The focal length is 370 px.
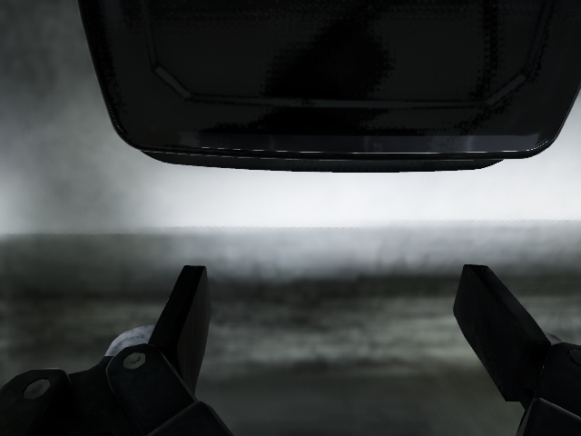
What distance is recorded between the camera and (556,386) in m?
0.078

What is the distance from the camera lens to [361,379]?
232 mm

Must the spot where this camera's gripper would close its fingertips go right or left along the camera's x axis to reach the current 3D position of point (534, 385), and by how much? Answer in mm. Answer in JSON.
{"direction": "right", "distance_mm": 44}

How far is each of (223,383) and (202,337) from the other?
0.135 metres

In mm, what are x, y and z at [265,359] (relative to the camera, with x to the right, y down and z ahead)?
(-16, 93, 245)

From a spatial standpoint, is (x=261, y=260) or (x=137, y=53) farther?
(x=261, y=260)

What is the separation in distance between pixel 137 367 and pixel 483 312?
9.6 cm

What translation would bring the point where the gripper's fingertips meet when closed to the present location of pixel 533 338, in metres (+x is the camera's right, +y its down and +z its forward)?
(0.046, 0.011, -0.048)

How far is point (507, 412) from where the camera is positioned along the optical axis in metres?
0.208

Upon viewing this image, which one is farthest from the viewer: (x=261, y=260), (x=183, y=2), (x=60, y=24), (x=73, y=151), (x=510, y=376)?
(x=261, y=260)

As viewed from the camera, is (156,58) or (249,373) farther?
(249,373)

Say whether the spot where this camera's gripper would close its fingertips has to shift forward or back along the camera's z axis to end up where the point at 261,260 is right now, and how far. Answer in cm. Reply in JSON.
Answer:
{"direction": "forward", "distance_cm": 9.2}

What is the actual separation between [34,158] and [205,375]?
162mm

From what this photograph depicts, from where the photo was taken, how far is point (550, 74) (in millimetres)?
136

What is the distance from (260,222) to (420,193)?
0.093m

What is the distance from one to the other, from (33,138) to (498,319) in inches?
8.90

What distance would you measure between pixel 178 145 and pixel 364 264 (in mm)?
138

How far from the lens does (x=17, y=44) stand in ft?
0.576

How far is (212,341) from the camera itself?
251 mm

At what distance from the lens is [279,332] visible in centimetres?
25.1

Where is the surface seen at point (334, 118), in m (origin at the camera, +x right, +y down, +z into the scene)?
(0.017, -0.038, 0.143)

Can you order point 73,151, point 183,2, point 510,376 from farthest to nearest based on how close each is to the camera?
point 73,151
point 183,2
point 510,376

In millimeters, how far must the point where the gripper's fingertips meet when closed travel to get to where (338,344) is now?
126

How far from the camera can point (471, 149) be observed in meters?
0.150

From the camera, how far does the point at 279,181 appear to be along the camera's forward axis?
0.209 metres

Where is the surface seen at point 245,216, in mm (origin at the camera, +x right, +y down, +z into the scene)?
(-26, -1, 220)
